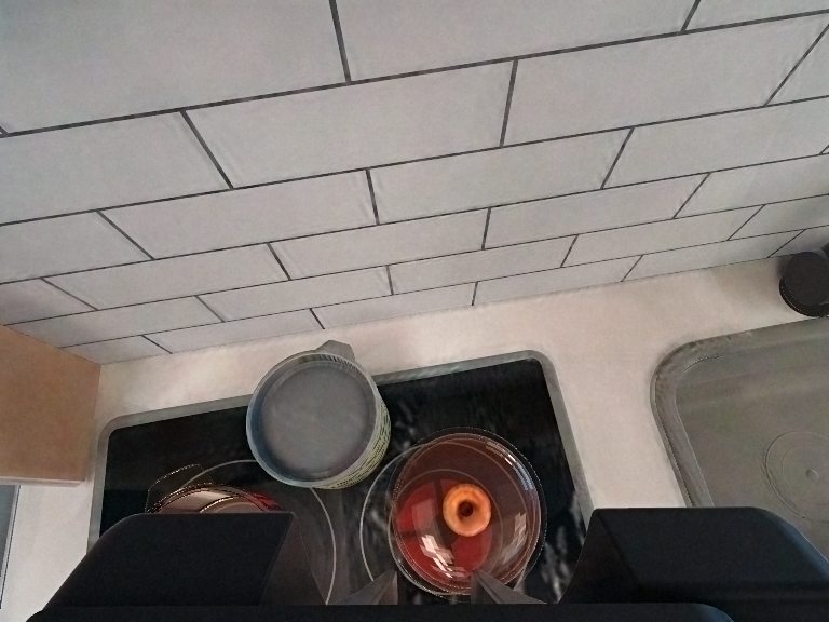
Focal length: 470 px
The remaining forward travel before the fingers are even with the clear pot lid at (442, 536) is 7.5 cm.
Lining the jaws up with the surface at (731, 255) requires a translation of 19.3 cm right and 5.9 cm up.
Measured left/right from the fingertips, the clear pot lid sits 0.7 cm right.
Your fingertips get to the surface at (327, 387) if you move the hand 5.2 cm left, 0.9 cm up and 10.3 cm forward.
The side offset from the fingertips to the surface at (63, 538) works out to 20.6 cm left.
The axial distance from the jaws to the surface at (63, 538) is 9.3 cm.
